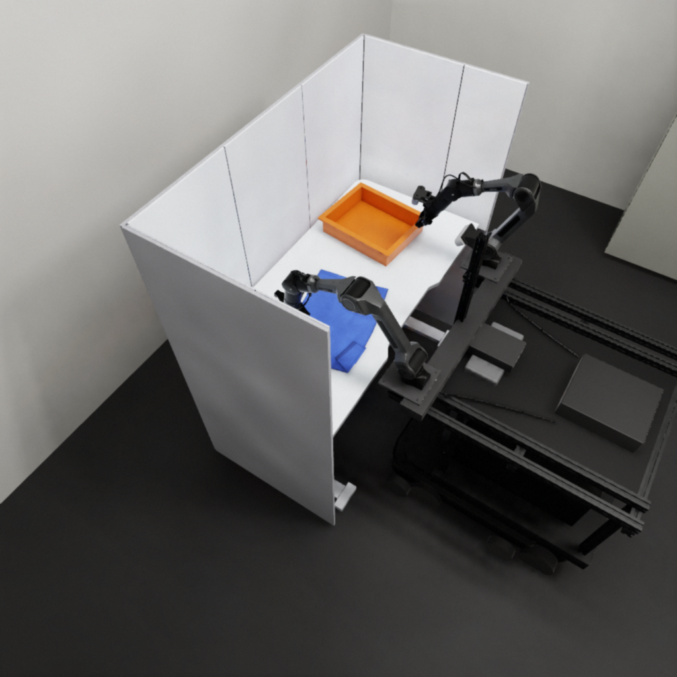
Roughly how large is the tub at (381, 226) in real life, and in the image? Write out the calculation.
Physical size ≈ 35.3 cm
Edge pixels: (336, 202), (410, 243)
Apparent size = √((410 - 336)² + (243 - 202)²) = 85 px
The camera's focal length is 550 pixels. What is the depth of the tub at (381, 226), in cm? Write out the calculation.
Depth = focal length · physical size / apparent size = 550 · 35.3 / 85 = 228.4 cm
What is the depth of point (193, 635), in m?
2.07
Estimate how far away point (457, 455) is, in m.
2.20
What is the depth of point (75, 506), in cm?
236.1
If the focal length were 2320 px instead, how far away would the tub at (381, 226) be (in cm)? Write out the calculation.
Depth = focal length · physical size / apparent size = 2320 · 35.3 / 85 = 963.5 cm
